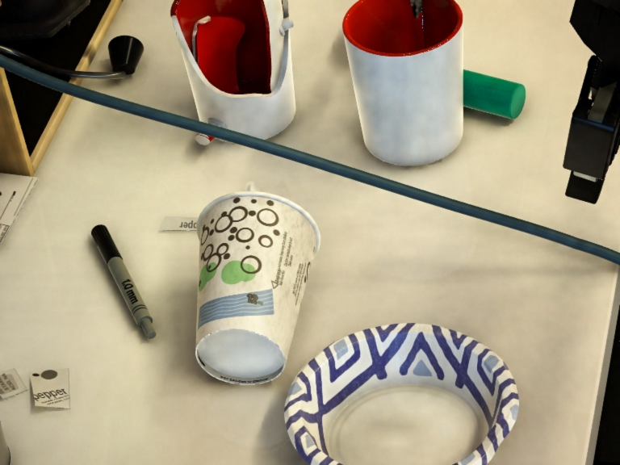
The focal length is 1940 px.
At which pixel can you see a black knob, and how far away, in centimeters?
[119, 50], 161.2 centimeters

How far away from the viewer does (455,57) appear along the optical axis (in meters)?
1.44

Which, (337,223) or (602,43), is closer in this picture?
(602,43)

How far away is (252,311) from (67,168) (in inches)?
11.97

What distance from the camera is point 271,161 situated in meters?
1.51

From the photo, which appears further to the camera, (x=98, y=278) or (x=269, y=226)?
(x=98, y=278)

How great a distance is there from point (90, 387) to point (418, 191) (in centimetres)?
26.7

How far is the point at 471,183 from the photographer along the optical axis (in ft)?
4.81

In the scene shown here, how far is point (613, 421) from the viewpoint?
52.68 inches

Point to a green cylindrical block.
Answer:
(494, 98)

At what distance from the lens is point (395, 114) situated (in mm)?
1451

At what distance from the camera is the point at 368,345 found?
4.259 ft

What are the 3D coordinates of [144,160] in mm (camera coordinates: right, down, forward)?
(-131, -57, 1530)

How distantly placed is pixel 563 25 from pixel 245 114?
290 millimetres

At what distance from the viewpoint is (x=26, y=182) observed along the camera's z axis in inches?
59.63

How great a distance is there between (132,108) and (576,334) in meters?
0.34

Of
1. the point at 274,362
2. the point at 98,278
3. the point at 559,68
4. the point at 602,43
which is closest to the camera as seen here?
the point at 602,43

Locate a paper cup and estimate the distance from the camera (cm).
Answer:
(255, 295), 129.9 cm

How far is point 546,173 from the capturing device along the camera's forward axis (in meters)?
1.47

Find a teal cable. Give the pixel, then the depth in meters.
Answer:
(215,131), 1.349 meters

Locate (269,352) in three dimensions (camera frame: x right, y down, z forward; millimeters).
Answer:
(-27, 81, 1306)
